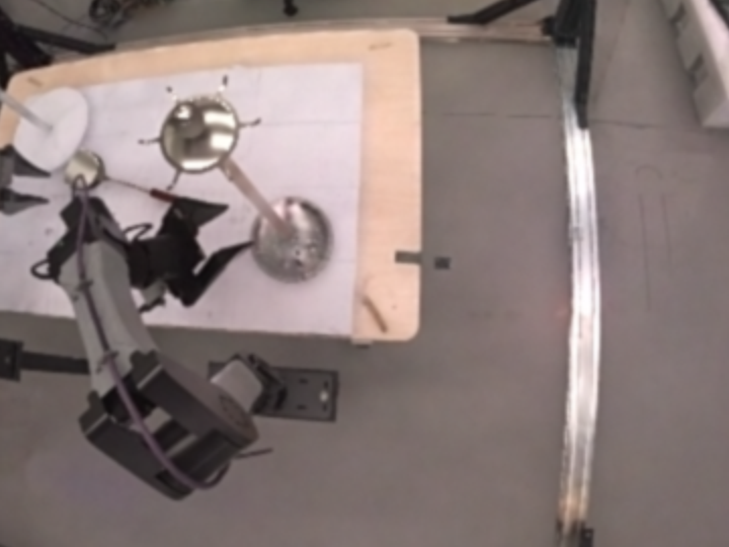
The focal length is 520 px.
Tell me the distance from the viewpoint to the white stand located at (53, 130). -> roughly 3.1 feet
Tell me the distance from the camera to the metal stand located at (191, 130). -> roughly 1.5 feet
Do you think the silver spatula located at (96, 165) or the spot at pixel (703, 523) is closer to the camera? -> the silver spatula located at (96, 165)
